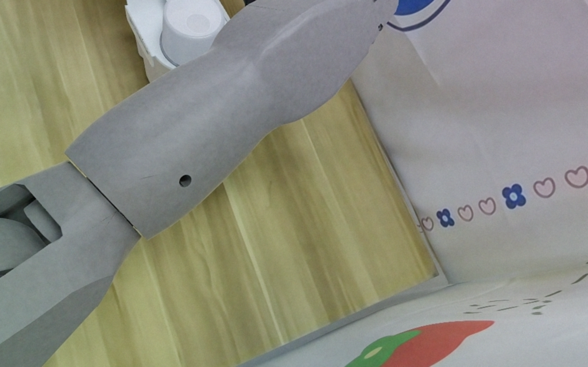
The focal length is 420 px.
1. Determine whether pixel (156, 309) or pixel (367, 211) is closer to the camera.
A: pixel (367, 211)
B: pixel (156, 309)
B
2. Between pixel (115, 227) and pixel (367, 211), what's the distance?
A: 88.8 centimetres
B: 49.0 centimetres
B
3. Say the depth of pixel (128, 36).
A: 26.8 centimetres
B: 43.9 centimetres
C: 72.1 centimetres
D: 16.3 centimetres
C
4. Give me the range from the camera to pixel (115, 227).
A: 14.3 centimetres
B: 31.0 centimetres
B
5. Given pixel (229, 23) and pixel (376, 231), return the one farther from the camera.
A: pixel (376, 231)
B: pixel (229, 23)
A
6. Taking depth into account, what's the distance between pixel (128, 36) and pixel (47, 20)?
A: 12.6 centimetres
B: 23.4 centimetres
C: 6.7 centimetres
A
